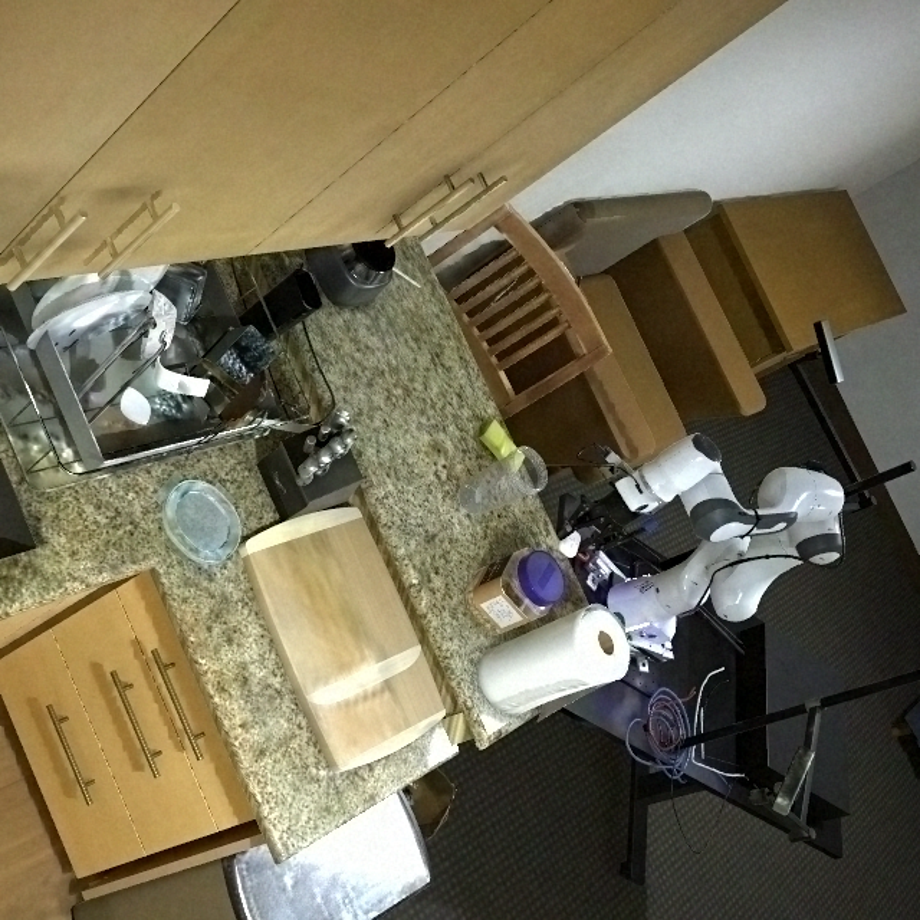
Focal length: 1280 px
The nearer to the camera, of the wooden chair located at (548, 273) and the white paper towel roll located at (558, 676), is the white paper towel roll.
In the comparison of the wooden cutting board located at (328, 657) and the clear tall plastic cup located at (496, 488), the larger is the wooden cutting board.
In the depth comparison of the clear tall plastic cup located at (496, 488) and the plate located at (107, 316), the closer one is the plate.
The span of the white paper towel roll located at (558, 676) along its longest direction is 0.3 meters.
